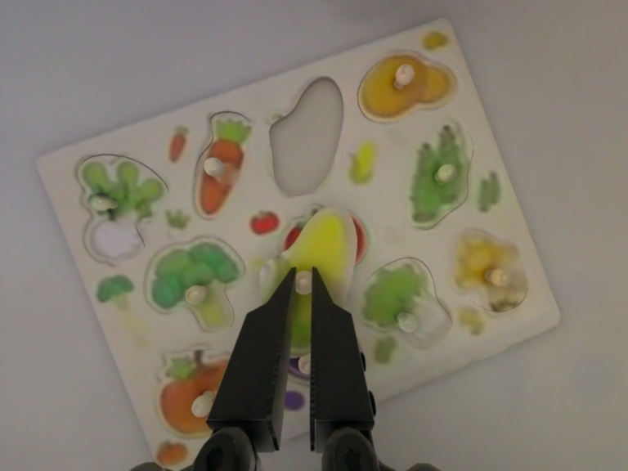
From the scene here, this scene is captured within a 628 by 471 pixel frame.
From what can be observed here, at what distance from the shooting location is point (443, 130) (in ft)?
0.428

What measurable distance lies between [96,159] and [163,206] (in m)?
0.052

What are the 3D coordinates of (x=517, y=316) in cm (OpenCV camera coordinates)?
(14.6, 5.8, 13.3)

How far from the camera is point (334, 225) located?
9.9cm

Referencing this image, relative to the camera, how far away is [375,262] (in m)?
0.129

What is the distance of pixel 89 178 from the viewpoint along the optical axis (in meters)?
0.121

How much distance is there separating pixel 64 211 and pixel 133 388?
0.125 m

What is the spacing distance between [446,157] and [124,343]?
0.829ft

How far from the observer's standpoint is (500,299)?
0.434 ft

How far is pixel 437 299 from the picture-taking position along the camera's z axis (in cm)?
13.1

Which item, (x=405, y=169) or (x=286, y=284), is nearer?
(x=286, y=284)

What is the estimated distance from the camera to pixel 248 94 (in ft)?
0.411

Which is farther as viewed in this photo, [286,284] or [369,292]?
[369,292]

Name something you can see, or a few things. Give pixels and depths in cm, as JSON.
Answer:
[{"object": "wooden vegetable puzzle board", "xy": [349, 153], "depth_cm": 12.8}]

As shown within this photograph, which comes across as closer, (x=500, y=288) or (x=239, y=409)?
(x=239, y=409)

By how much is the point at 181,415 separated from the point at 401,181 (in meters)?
0.218

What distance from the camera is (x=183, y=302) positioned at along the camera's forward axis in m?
0.124

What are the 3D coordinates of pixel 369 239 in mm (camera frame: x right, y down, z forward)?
(38, 3, 129)
